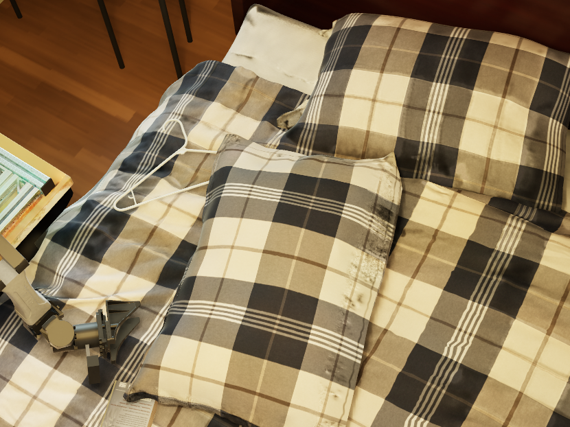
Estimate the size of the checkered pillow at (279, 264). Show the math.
Actual span ≈ 66.6 cm
Edges: (231, 421), (313, 155)
Span in the image = √((313 − 231)² + (421 − 155)²) = 278 px
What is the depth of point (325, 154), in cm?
217.8
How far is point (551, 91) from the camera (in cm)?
205.8
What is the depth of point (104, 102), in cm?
320.1
